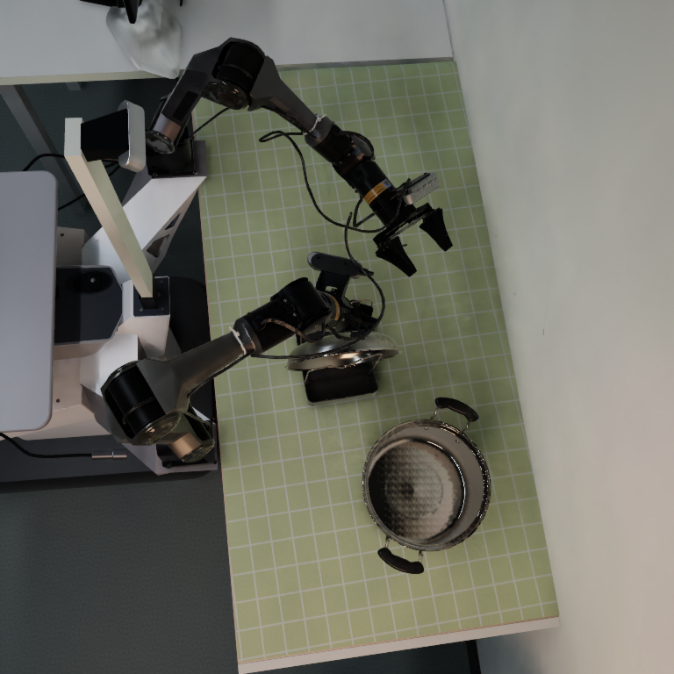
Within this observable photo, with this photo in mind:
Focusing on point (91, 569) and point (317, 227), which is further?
point (91, 569)

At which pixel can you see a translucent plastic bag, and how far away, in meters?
(146, 46), 1.631 meters

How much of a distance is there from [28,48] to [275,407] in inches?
38.27

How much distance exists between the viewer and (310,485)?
4.533ft

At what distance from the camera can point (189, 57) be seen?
1.638 meters

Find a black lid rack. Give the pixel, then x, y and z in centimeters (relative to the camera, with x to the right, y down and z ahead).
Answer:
[322, 383], at (-2.8, 9.0, 143.7)

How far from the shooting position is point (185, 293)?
2061 mm

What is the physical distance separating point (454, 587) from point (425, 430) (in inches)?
11.53

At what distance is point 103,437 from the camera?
193.1 cm

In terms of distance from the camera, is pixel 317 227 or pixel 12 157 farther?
pixel 12 157

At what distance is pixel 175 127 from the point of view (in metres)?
1.361

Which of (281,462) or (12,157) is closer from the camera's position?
(281,462)

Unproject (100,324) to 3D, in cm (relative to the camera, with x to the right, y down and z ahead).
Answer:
(-46.7, -2.5, 144.9)

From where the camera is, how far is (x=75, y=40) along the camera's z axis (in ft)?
5.347

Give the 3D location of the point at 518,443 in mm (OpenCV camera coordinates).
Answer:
(354, 208, 1433)

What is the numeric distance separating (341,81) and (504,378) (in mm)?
751

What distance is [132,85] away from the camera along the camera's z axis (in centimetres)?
245.7

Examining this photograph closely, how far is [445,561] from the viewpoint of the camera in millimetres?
1360

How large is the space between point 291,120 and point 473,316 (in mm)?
552

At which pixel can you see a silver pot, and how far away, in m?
[408, 475], 1.399 m
